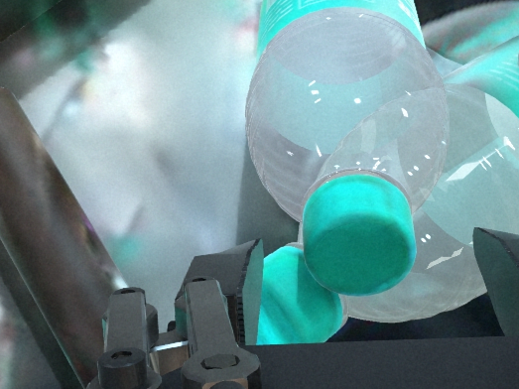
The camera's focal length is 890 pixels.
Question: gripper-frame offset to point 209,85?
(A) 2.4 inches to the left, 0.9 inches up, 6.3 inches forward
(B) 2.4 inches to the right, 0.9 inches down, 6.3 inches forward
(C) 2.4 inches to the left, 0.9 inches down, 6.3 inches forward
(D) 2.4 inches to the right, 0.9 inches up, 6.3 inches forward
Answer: (A) 2.4 inches to the left, 0.9 inches up, 6.3 inches forward

